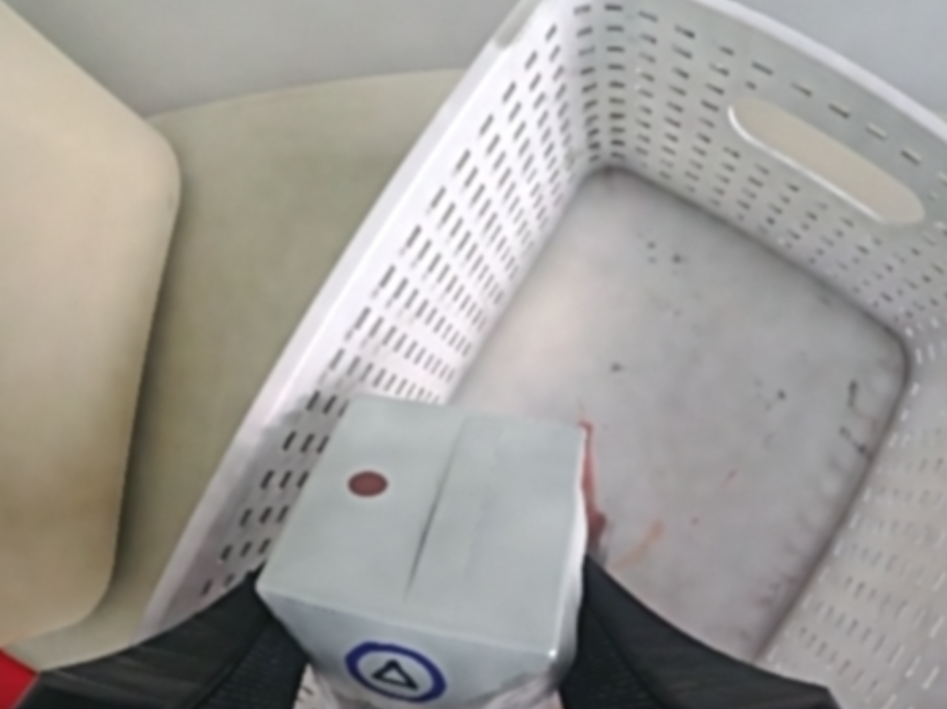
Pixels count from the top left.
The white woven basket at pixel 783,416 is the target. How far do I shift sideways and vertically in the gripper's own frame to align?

right 107 millimeters, then up 23 millimeters

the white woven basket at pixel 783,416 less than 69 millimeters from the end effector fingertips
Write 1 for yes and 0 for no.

0

